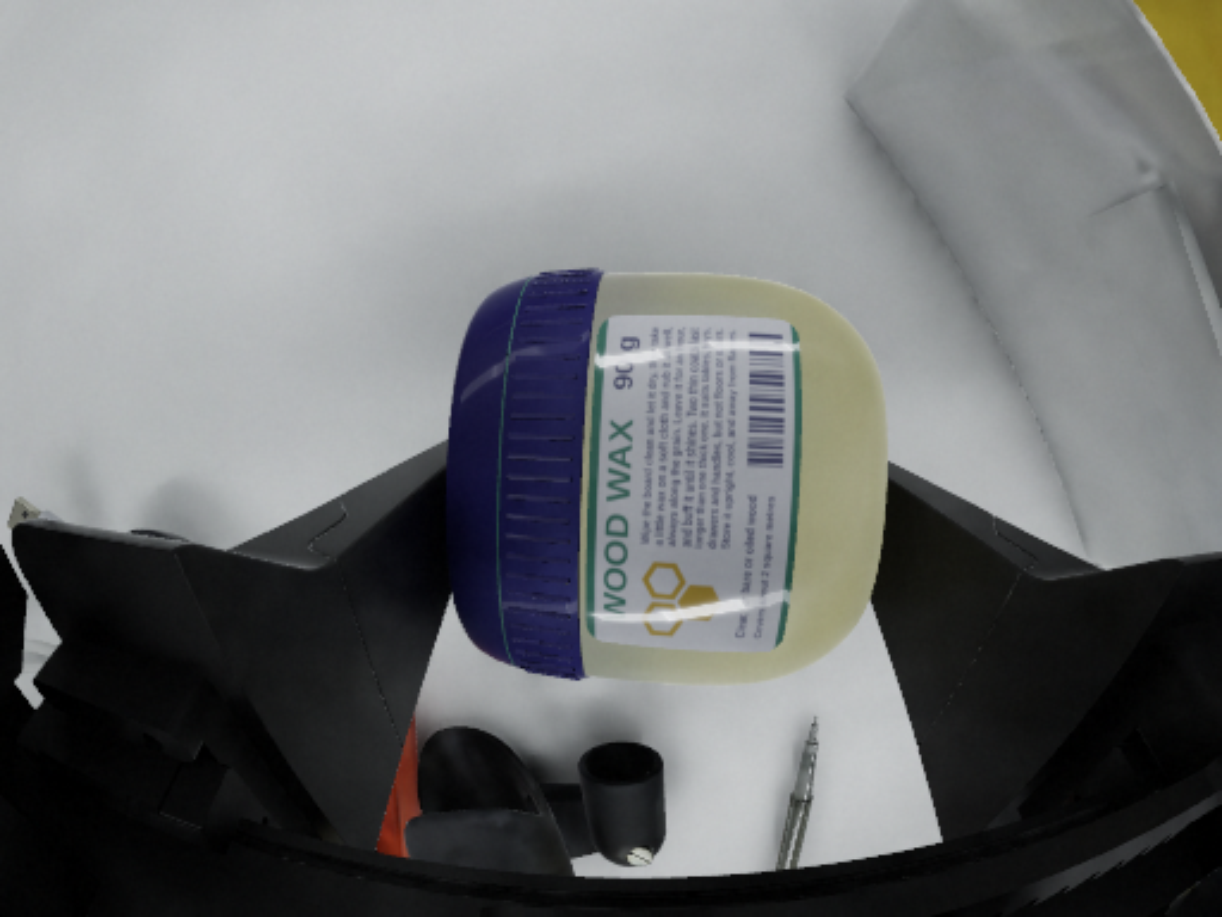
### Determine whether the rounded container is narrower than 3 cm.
no

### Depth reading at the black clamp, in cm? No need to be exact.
Somewhere near 13 cm.

